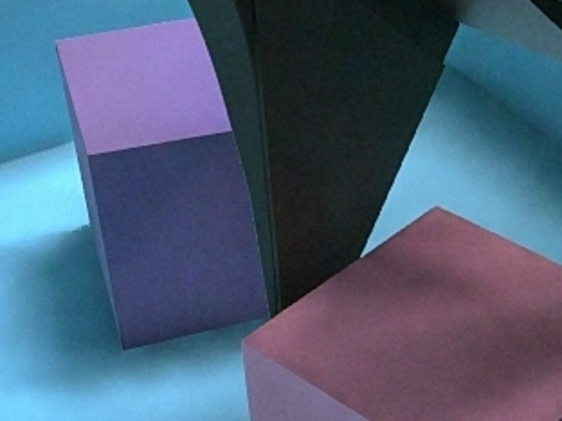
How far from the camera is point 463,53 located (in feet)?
1.498

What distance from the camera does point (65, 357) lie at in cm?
35.7

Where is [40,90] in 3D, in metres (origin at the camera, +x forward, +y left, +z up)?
(0.428, 0.074, 0.037)

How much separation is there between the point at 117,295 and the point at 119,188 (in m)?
0.032

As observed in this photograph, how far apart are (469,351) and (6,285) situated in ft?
0.556

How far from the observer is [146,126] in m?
0.331

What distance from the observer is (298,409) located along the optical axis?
0.259 m

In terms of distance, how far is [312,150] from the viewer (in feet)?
0.893

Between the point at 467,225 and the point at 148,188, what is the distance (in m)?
0.083

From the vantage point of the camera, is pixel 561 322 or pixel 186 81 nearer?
pixel 561 322

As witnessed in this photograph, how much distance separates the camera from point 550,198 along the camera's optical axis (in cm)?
39.8

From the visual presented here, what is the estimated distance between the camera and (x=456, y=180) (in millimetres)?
409

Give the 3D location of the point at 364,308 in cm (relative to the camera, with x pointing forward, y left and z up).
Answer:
(26.8, -1.6, -1.9)

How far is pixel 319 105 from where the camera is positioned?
0.884 feet

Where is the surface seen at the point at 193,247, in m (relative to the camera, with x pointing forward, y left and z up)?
(0.344, 0.022, -0.009)

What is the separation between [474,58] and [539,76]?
3.6 cm

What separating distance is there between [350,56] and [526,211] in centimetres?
13.9

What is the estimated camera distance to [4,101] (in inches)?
16.72

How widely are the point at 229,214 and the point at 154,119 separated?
1.18 inches
